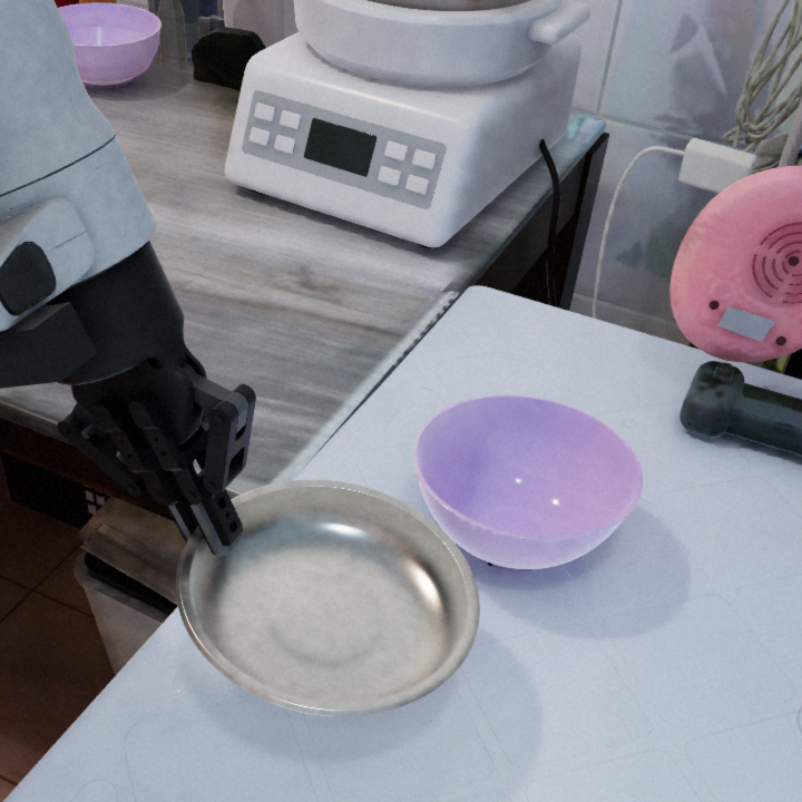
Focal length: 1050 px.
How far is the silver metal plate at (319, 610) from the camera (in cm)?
57.9
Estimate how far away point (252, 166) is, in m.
1.06
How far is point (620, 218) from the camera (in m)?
1.40
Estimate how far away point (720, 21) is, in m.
1.21
